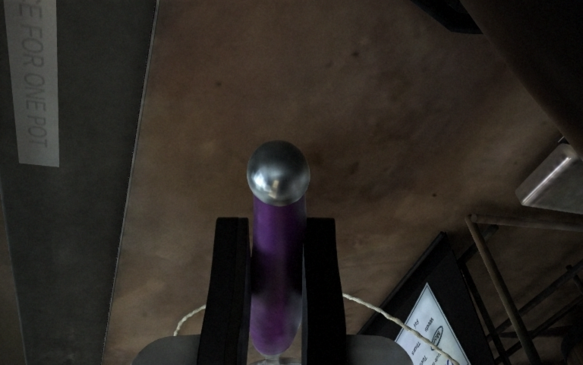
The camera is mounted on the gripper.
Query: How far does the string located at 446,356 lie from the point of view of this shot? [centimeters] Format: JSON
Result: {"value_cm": 22.8}
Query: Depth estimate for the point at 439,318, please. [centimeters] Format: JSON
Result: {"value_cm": 26.7}
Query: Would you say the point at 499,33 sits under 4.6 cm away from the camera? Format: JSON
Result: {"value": false}
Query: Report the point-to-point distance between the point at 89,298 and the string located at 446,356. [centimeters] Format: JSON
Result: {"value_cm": 19.1}
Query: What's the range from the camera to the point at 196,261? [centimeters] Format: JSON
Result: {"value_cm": 26.7}
